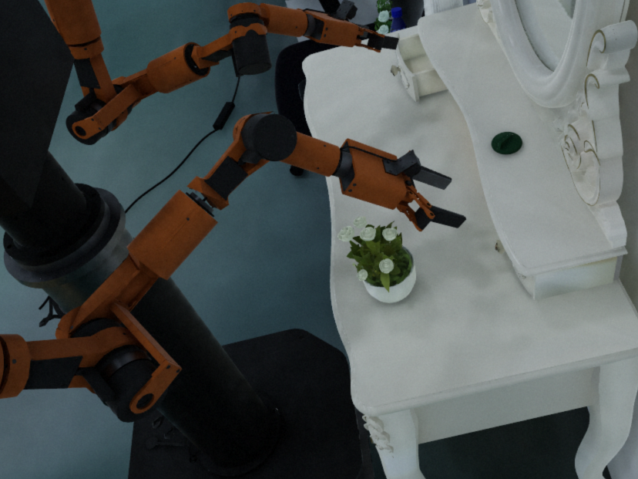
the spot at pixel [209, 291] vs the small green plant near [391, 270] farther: The spot at pixel [209, 291].
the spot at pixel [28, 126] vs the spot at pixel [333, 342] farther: The spot at pixel [333, 342].
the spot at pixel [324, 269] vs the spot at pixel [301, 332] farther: The spot at pixel [324, 269].
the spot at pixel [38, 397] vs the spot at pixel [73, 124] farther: The spot at pixel [38, 397].
